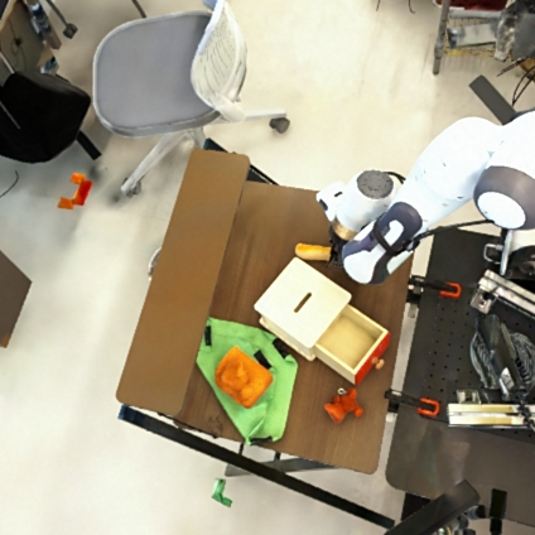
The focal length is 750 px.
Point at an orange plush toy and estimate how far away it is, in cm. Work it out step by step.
Location: (347, 401)
Endpoints: (327, 410), (355, 400)
Size in the image = sqrt((355 - 327)^2 + (410 - 400)^2) = 30 px
True size ≈ 6.6 cm
Depth = focal length * true size / size in the image = 750 * 6.6 / 30 = 165.0 cm
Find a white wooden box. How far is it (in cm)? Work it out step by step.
Location: (305, 299)
Endpoints: (272, 284), (382, 366)
Size in the image = sqrt((382 - 272)^2 + (366 - 284)^2) = 137 px
True size ≈ 28.4 cm
Depth = focal length * true size / size in the image = 750 * 28.4 / 137 = 155.5 cm
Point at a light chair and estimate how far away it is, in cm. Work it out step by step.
Location: (169, 61)
Endpoints: (93, 73), (242, 30)
Size in the image = sqrt((242 - 93)^2 + (73 - 30)^2) = 155 px
True size ≈ 50.8 cm
Depth = focal length * true size / size in the image = 750 * 50.8 / 155 = 245.8 cm
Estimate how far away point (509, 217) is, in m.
1.040
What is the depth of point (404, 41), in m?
2.828
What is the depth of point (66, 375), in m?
2.507
